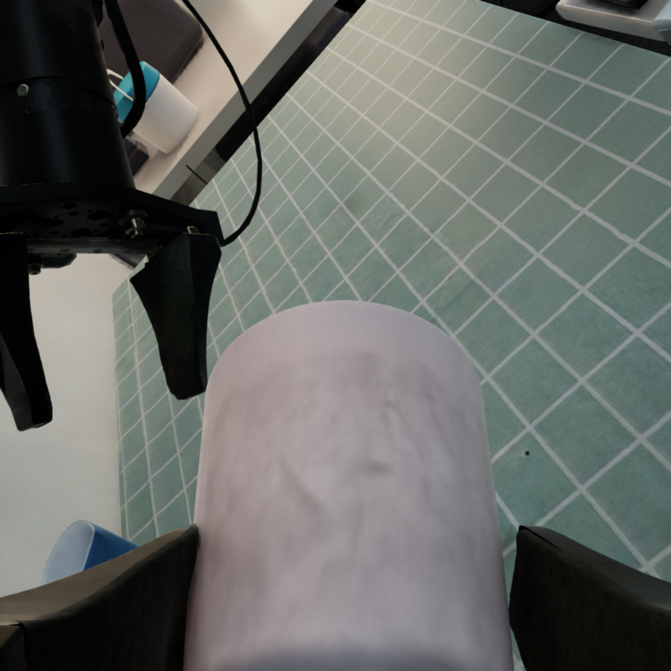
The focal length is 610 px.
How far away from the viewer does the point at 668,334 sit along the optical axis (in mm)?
321

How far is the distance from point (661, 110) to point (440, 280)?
17.9cm

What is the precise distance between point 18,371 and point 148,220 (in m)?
0.094

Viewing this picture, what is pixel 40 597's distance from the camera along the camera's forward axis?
78 mm

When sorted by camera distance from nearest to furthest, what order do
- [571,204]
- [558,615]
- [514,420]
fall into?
[558,615] < [514,420] < [571,204]

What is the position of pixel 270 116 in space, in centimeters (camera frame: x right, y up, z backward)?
(-8.8, 29.8, -83.0)

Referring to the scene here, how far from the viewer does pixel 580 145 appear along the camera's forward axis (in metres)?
0.426

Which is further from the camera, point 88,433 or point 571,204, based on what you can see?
point 88,433

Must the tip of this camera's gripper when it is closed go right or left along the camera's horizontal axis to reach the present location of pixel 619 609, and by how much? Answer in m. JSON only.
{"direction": "right", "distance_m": 0.035}

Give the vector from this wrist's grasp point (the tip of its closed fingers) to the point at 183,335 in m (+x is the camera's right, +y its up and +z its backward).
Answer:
(-0.073, 0.051, -0.156)

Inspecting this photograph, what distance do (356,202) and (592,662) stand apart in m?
0.526

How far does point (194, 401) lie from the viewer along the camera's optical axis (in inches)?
24.16

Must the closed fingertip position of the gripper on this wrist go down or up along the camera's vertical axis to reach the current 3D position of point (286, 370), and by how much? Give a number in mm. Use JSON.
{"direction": "up", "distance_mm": 43}

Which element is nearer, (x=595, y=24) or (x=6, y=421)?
(x=595, y=24)

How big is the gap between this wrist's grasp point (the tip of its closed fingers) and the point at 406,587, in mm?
34

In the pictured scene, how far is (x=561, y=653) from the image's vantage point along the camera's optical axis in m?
0.100

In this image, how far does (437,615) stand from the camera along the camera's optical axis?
9.4cm

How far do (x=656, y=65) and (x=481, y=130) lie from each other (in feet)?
0.441

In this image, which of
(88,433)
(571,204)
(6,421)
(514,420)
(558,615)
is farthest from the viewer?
(88,433)

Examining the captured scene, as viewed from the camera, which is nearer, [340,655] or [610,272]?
[340,655]

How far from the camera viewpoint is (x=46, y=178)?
245 mm

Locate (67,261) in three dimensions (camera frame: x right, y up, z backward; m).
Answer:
(-0.150, 0.042, -0.342)

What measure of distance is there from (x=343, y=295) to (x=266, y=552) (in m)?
0.434

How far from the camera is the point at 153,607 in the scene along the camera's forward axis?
0.318 feet

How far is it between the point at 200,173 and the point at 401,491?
6.516 ft

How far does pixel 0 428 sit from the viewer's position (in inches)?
22.59

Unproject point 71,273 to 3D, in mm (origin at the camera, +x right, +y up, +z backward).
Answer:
(-382, 90, -883)
